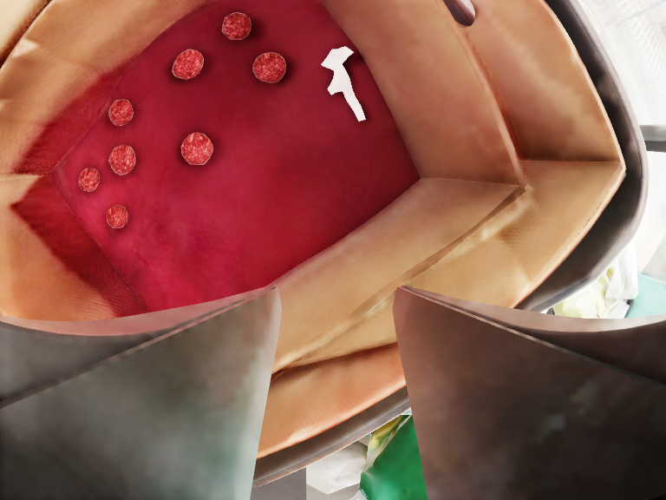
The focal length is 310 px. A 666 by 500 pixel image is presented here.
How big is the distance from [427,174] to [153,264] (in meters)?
0.32

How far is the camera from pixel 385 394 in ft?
0.39

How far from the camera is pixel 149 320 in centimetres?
3.6

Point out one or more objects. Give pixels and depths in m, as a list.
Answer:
- brown cardboard box [445,70]: 0.157 m
- white scrap [343,82]: 0.256 m

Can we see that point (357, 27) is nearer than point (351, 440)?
No

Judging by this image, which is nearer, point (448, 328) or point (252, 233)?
point (448, 328)

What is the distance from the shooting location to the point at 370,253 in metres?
0.21

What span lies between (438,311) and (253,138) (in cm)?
26.9

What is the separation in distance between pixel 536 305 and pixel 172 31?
34.9cm

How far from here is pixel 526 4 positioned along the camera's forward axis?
9.4 centimetres

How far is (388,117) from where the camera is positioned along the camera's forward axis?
0.938 ft

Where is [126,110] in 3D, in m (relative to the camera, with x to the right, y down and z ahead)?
(-0.195, -0.131, 0.223)

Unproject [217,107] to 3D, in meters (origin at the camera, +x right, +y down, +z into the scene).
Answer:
(-0.109, -0.134, 0.254)

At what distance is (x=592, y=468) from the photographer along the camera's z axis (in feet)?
0.05

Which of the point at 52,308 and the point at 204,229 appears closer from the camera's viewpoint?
the point at 52,308

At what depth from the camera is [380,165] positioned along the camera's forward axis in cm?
30.0

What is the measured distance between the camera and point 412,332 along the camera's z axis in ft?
0.25

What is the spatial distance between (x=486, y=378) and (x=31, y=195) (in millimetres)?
391
